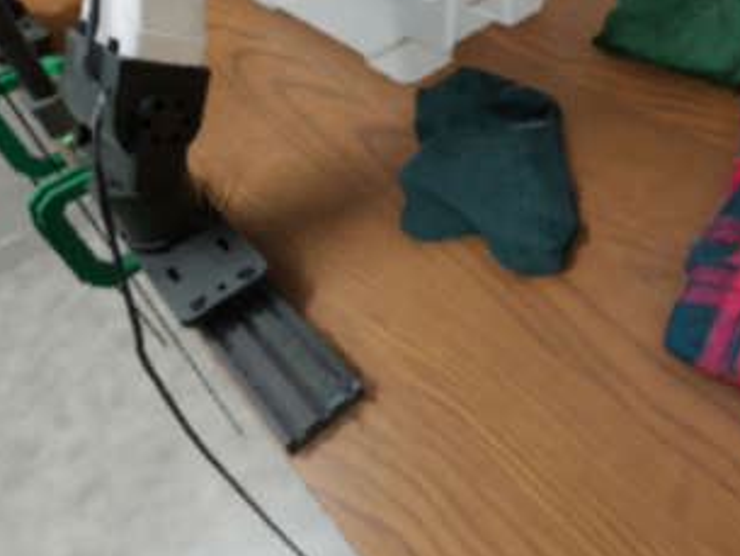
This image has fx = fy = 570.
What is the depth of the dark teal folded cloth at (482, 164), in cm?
48.3
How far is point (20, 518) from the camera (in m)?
1.06
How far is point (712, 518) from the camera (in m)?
0.32
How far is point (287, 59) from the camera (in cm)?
69.1
